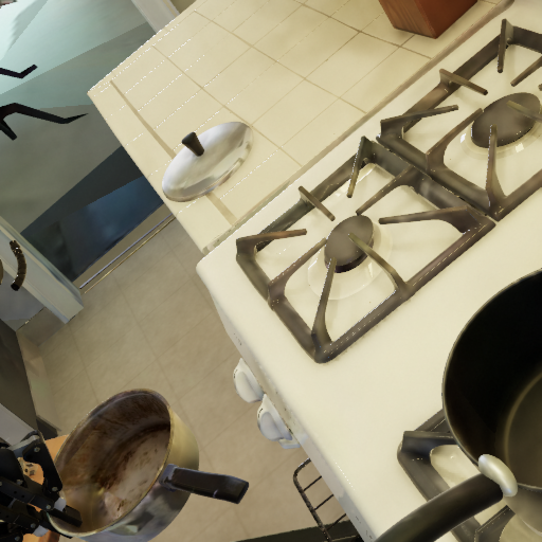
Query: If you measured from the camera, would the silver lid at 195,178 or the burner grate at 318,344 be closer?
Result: That's the burner grate.
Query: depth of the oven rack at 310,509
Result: Approximately 113.8cm.
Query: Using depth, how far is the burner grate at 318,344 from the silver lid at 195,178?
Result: Estimated: 44.2cm.
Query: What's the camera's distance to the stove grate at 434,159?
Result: The stove grate at 434,159 sits about 94.4cm away.
